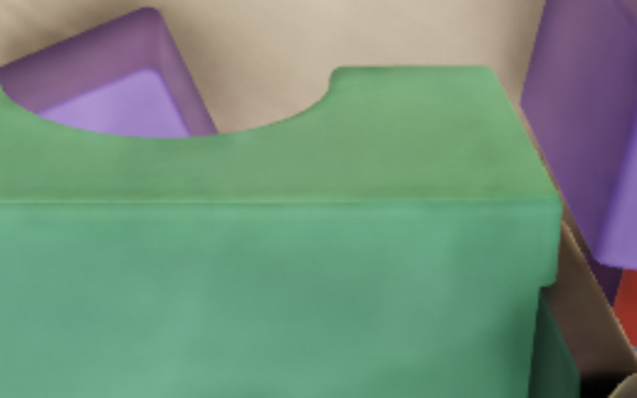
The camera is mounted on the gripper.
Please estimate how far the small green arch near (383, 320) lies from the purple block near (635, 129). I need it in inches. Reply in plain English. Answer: Roughly 4.8 inches in a straight line.
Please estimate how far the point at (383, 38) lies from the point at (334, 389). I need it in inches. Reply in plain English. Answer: Roughly 7.3 inches in a straight line.
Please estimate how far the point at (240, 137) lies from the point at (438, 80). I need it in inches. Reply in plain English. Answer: Roughly 1.1 inches in a straight line.
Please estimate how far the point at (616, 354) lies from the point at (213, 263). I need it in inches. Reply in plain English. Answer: Roughly 1.5 inches in a straight line.
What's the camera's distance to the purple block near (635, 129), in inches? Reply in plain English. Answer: 11.2 inches.
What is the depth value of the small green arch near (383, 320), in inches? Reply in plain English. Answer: I'd say 6.8 inches.
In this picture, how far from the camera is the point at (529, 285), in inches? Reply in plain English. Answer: 6.8 inches from the camera.
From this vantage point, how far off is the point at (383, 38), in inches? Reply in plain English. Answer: 14.0 inches.
